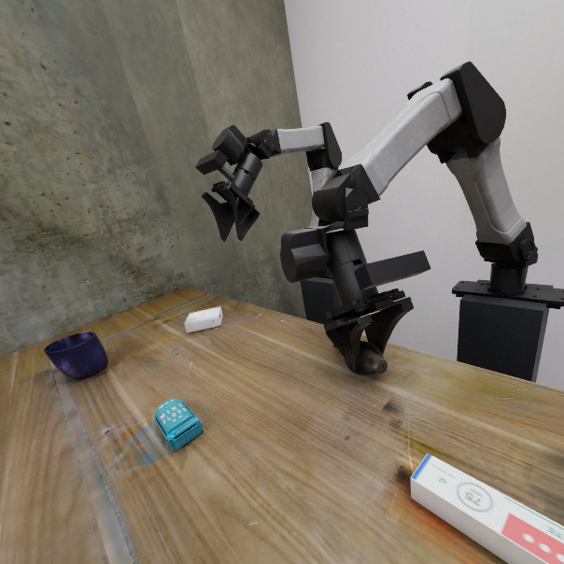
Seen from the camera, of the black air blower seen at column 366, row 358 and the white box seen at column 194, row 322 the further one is the white box.
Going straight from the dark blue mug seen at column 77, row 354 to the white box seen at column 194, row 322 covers 248 millimetres.
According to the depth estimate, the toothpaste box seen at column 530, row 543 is 186 millimetres from the camera.
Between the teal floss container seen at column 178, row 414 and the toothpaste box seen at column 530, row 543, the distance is 382 millimetres.
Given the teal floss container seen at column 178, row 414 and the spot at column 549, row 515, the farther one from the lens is the teal floss container seen at column 178, row 414.
